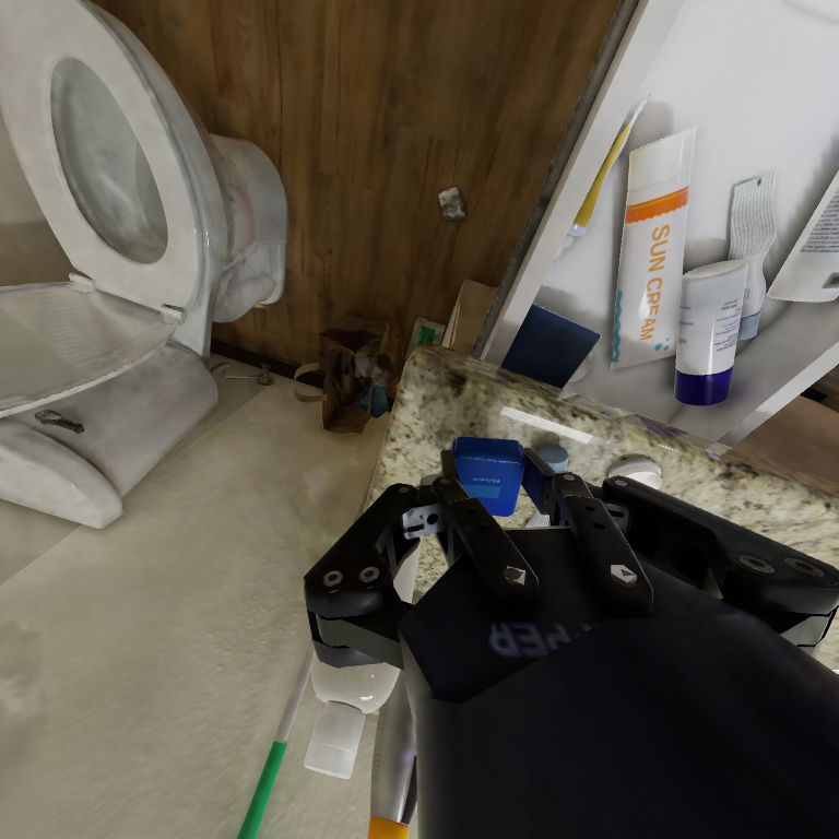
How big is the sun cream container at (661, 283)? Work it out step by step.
True span: about 14.1 cm
Opposite edges: (642, 362), (657, 182)
Span in pixels = sqrt((657 - 642)^2 + (362 - 182)^2) = 181 px
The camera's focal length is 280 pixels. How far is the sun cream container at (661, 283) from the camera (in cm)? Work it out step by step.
Distance = focal length * true span / span in pixels = 280 * 14.1 / 181 = 21.8 cm
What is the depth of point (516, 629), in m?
0.061
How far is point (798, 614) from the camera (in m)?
0.067
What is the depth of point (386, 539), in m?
0.096
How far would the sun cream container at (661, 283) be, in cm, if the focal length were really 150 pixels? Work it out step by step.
Distance = focal length * true span / span in pixels = 150 * 14.1 / 181 = 11.7 cm
